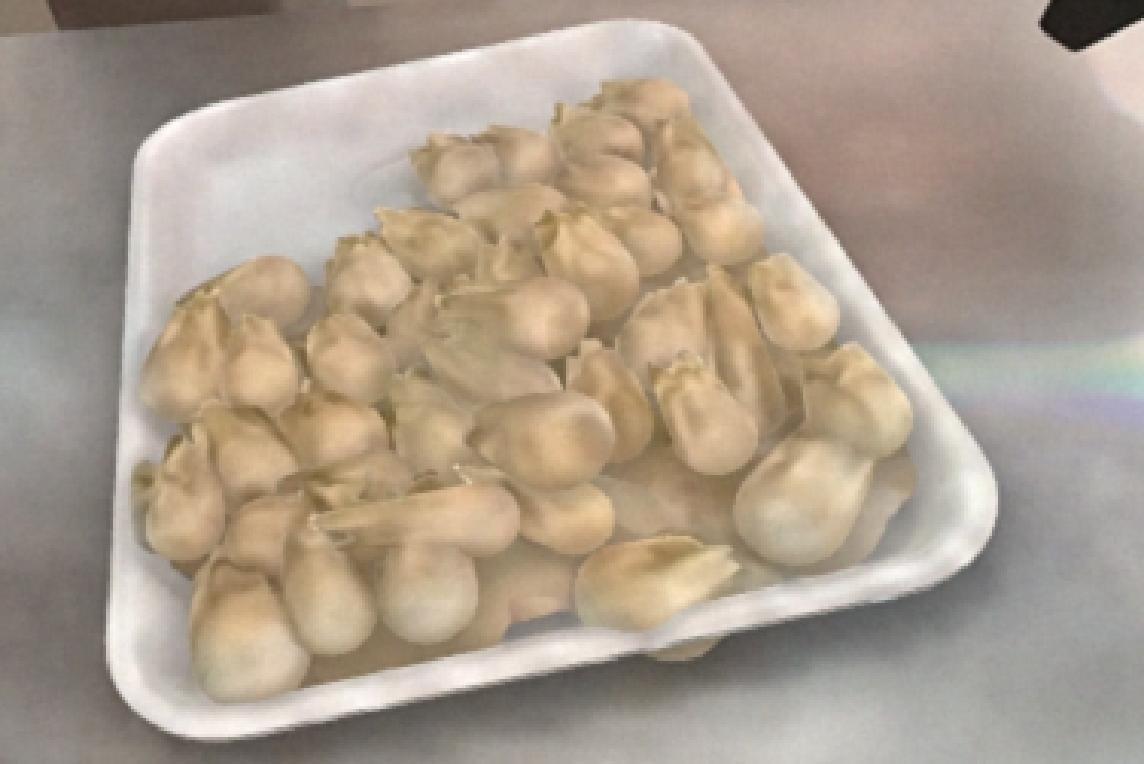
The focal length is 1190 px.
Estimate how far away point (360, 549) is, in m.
0.326
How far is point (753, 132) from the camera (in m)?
0.460
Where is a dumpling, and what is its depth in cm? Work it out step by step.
Position in the image: (424, 607)
Edges: (374, 593), (477, 593)
Apparent size = 477 − 374 = 103 px
Actual size ≈ 2.7 cm
Depth = focal length × actual size / apparent size = 1190 × 2.7 / 103 = 31.2 cm
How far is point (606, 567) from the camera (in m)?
0.313
